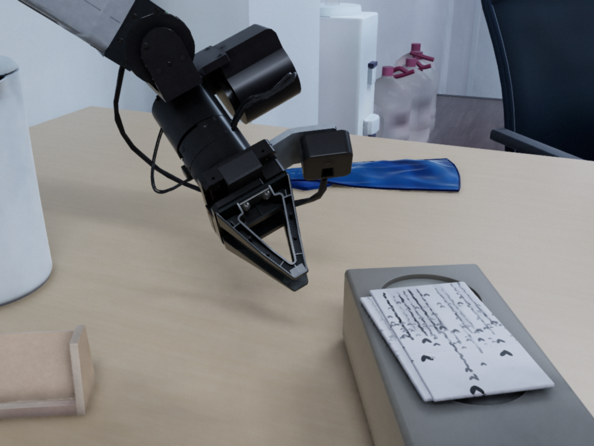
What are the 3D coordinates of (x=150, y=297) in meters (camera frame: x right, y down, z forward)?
(-0.150, 0.076, 0.664)

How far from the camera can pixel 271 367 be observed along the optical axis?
55.7 cm

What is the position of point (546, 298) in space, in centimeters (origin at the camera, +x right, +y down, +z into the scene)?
(25.2, 7.6, 66.5)

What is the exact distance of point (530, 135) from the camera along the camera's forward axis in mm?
1700

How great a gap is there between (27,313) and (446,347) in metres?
0.411

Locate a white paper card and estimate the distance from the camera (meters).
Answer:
[461,344], 0.451 meters

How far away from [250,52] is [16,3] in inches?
33.83

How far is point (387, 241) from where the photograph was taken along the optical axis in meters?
0.788

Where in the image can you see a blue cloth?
(415,178)

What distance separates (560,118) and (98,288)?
4.719 ft

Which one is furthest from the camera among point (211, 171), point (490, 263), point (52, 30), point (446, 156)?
point (52, 30)

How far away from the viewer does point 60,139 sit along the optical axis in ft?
3.889

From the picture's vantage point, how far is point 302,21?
1.878m

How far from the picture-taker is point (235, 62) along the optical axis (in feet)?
1.855

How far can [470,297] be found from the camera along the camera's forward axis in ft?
1.679

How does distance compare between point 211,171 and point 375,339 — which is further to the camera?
point 211,171

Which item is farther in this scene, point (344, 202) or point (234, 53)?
point (344, 202)

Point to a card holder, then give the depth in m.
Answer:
[48, 357], 0.504 m

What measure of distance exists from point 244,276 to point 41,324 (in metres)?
0.209

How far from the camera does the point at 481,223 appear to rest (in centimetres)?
83.7
